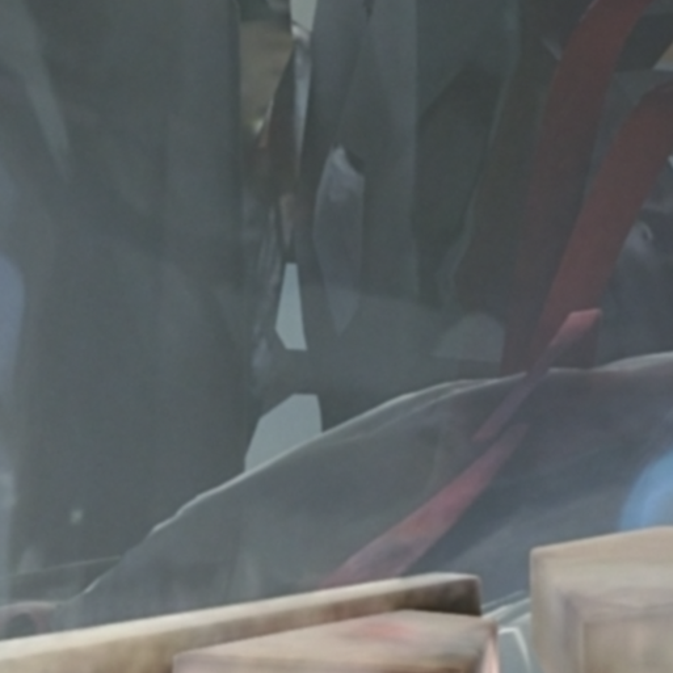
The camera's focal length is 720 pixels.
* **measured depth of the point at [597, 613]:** 7 cm
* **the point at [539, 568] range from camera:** 10 cm
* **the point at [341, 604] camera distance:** 12 cm
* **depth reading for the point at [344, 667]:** 8 cm
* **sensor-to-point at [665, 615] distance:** 7 cm
